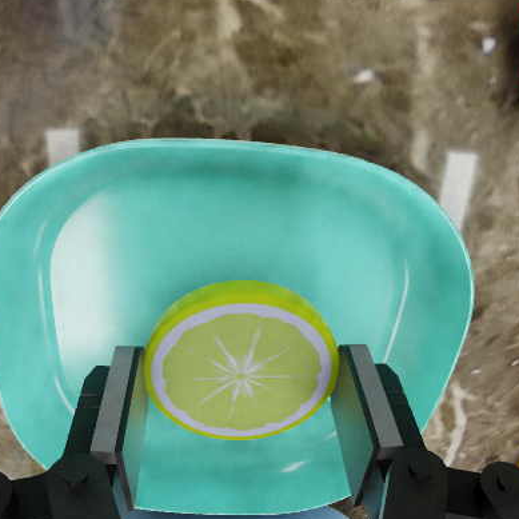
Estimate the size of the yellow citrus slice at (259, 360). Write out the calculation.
Actual span ~ 5.0 cm
Edge pixels: (142, 360), (338, 360)
Span in the image = 338 - 142 = 196 px
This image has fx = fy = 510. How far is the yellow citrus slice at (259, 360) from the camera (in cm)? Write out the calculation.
Distance from the camera = focal length * actual span / span in the image = 510 * 5.0 / 196 = 13.0 cm
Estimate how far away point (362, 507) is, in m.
0.21
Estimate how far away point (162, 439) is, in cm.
18.0
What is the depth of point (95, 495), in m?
0.09
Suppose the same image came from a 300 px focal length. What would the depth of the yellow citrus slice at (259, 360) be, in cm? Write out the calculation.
Distance from the camera = focal length * actual span / span in the image = 300 * 5.0 / 196 = 7.7 cm
